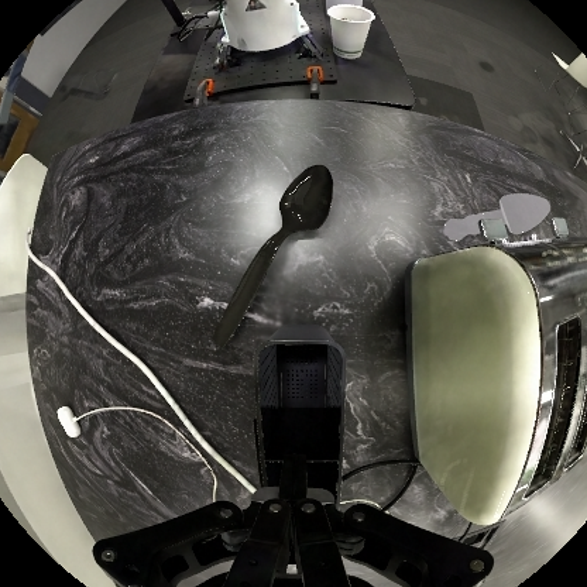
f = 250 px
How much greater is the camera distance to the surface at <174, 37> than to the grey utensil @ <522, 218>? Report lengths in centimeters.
15.6 centimetres
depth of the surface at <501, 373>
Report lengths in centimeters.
10.9 centimetres
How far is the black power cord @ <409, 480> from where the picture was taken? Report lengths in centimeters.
24.7 centimetres
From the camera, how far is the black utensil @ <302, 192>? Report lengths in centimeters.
26.1 centimetres
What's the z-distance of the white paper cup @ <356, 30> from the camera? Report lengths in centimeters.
27.0 centimetres
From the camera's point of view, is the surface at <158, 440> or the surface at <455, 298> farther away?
The surface at <158, 440>
